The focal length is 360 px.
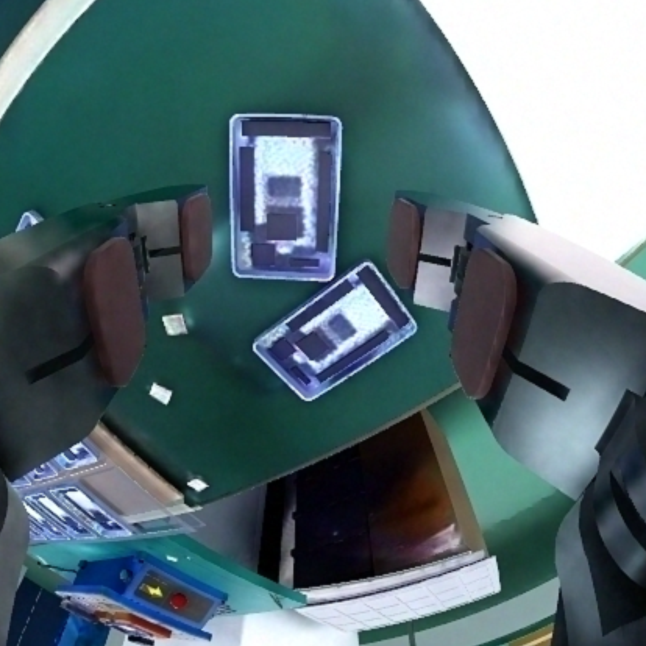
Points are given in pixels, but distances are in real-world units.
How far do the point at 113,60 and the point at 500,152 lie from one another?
25.7cm

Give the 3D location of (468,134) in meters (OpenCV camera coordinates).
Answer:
(0.094, -0.115, 0.193)

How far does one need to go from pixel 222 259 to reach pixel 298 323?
67mm

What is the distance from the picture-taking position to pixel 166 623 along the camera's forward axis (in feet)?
1.541

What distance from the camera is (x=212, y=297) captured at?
0.779ft

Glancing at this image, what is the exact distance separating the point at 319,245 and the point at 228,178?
2.75 inches

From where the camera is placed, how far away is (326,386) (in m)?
0.267

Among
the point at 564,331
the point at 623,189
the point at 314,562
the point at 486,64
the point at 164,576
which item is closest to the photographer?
the point at 564,331

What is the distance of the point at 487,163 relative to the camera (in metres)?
0.201

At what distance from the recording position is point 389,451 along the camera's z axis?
43.14 inches

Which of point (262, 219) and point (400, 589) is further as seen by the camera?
point (400, 589)

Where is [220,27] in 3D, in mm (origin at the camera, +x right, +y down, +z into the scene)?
(-57, -173, 155)

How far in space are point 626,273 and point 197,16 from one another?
23.8 centimetres

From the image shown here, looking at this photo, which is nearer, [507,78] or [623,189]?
[507,78]

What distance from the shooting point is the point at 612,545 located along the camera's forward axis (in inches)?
1.17

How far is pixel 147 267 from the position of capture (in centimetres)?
10.4

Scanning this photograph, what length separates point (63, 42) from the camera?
5.65 inches

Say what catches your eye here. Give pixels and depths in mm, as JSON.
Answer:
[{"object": "shallow rectangular casing", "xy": [306, 188], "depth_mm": 205}, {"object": "tan tray", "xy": [120, 490], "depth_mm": 318}]
